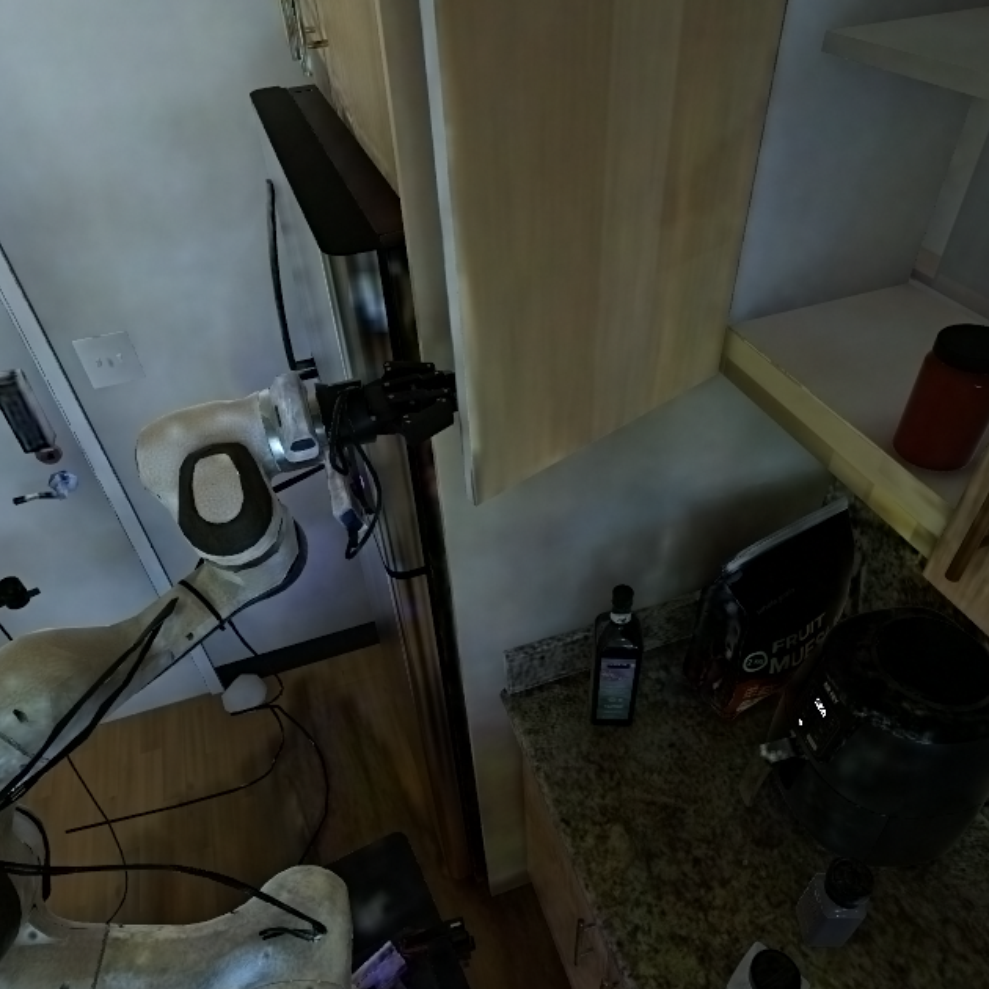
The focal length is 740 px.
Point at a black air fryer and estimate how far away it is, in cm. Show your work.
Position in the image: (872, 716)
Endpoints: (852, 615), (966, 830)
Apparent size = sqrt((966 - 852)**2 + (830 - 615)**2) = 243 px
Actual size ~ 31.8 cm
Distance from the camera = focal length * actual size / apparent size = 740 * 31.8 / 243 = 96.8 cm
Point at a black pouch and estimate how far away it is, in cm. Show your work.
Position in the image: (746, 636)
Endpoints: (697, 694), (847, 507)
Apparent size = sqrt((847 - 697)**2 + (694 - 507)**2) = 240 px
Actual size ~ 40.0 cm
Distance from the camera = focal length * actual size / apparent size = 740 * 40.0 / 240 = 123.3 cm
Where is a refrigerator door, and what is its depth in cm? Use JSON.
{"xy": [361, 295], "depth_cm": 81.4}
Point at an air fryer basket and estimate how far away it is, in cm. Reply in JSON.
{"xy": [851, 824], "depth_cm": 100.7}
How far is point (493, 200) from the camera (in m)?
0.627
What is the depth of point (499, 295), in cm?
68.7
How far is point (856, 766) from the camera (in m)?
0.952
